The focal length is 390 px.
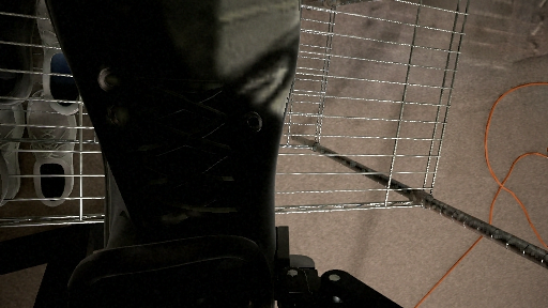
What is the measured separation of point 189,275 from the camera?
0.17 meters

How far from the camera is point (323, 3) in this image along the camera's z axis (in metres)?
1.04

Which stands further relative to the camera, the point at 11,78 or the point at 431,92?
the point at 431,92

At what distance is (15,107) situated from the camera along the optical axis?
0.90 metres

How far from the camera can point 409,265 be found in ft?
5.17

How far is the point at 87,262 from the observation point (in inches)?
4.79

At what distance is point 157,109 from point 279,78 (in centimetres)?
6.5

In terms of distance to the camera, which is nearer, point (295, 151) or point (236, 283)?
point (236, 283)

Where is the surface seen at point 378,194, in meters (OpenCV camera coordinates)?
(0.379, 0.146, 1.423)

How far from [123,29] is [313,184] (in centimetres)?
119.9

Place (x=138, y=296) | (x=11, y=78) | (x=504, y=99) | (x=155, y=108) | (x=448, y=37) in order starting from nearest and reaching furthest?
1. (x=155, y=108)
2. (x=138, y=296)
3. (x=11, y=78)
4. (x=448, y=37)
5. (x=504, y=99)

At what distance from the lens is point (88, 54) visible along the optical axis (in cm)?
13.5

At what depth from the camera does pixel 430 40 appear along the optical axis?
4.396 ft

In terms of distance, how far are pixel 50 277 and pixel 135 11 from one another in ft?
2.75

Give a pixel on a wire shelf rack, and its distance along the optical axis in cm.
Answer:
(426,201), 70.2 cm

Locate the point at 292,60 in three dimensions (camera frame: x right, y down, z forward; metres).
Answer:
(0.009, -0.043, 0.181)

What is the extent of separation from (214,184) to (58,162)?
0.92 metres

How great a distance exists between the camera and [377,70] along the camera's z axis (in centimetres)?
129.0
